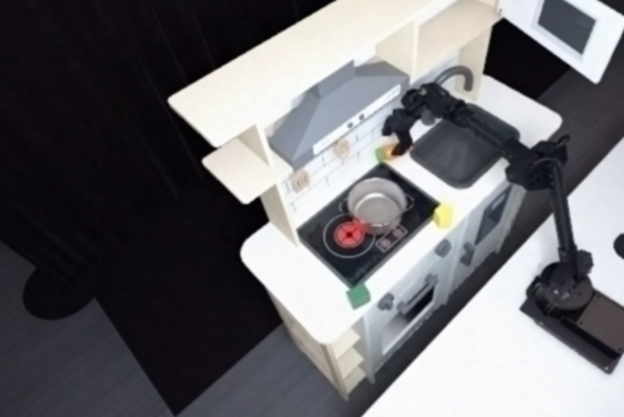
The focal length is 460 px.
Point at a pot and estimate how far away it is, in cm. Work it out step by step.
Pixel: (381, 216)
Edge pixels: (356, 226), (396, 183)
Apparent size = √((396 - 356)² + (226 - 183)²) = 59 px
Real size ≈ 12.6 cm
Depth = focal length × real size / apparent size = 460 × 12.6 / 59 = 98.2 cm
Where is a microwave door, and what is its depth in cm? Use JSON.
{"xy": [576, 18], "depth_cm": 78.3}
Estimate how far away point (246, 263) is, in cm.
93.8
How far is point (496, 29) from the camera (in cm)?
223.2
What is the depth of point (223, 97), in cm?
63.6
